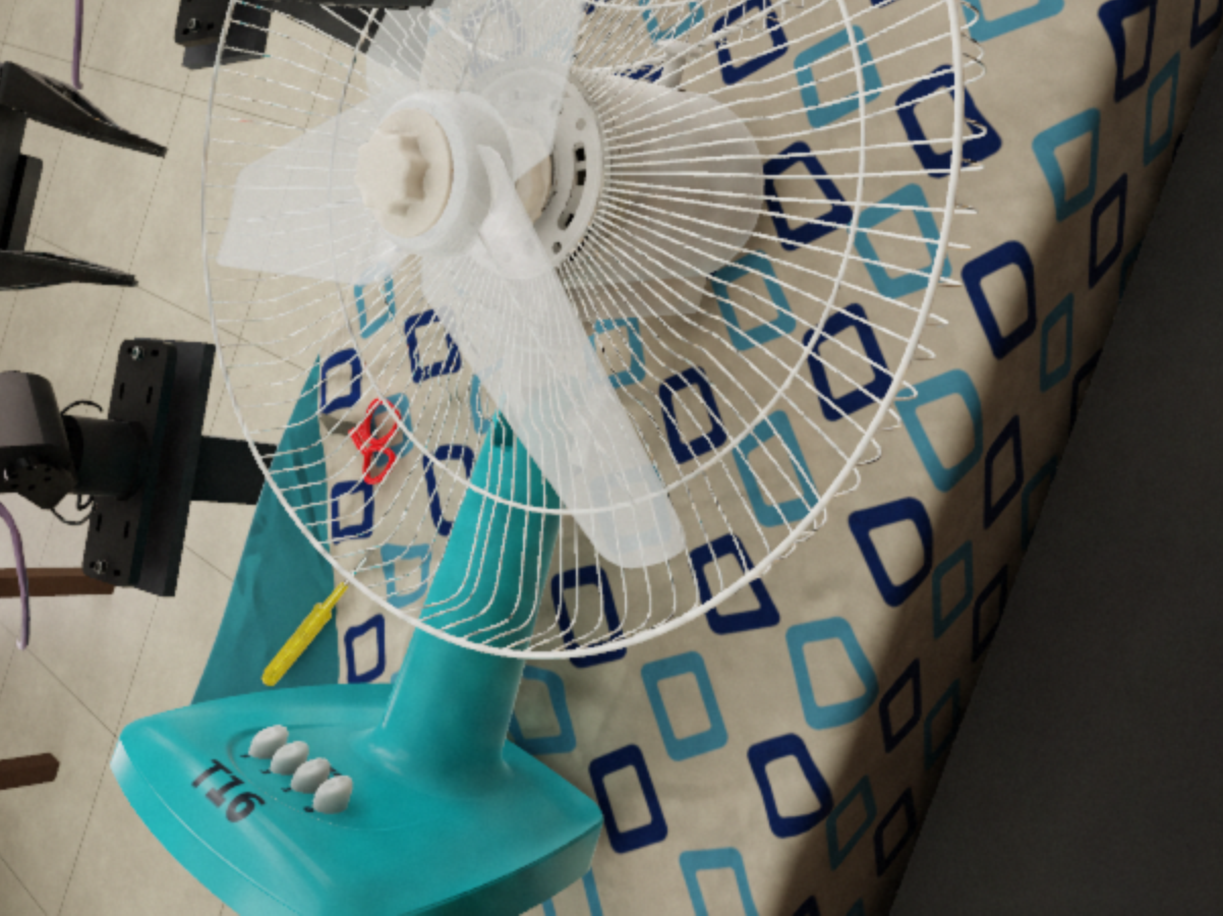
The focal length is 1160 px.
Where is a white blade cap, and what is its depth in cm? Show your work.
Position in the image: (405, 208)
Edge pixels: (372, 136), (445, 209)
Apparent size = sqrt((445 - 372)^2 + (209 - 136)^2) = 103 px
True size: about 4.6 cm
Depth = focal length * true size / apparent size = 1160 * 4.6 / 103 = 51.8 cm
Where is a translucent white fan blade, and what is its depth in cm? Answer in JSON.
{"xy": [497, 29], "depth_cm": 51.0}
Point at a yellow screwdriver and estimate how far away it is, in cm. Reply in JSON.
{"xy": [292, 646], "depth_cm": 81.8}
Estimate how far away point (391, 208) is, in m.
0.509
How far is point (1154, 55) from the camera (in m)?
0.586
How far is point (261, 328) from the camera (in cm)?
210.5
